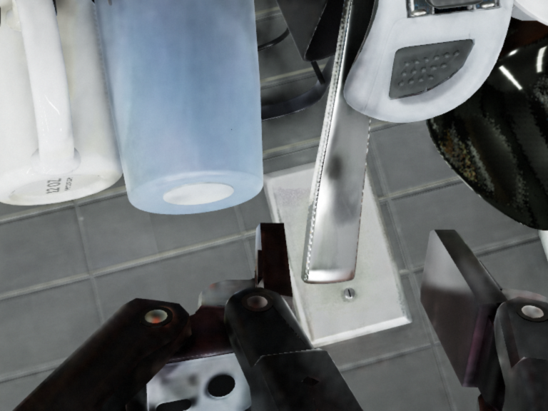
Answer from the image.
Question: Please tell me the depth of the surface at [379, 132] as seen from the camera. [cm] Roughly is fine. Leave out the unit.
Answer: 43

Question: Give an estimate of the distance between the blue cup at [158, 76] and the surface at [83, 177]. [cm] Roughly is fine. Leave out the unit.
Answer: 7

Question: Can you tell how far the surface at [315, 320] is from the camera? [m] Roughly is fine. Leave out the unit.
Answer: 0.40

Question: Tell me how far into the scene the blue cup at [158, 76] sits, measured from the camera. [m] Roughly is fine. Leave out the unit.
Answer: 0.32

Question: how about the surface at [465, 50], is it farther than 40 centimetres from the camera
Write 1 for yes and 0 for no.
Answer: 0

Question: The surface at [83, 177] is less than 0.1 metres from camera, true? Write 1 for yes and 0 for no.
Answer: 0

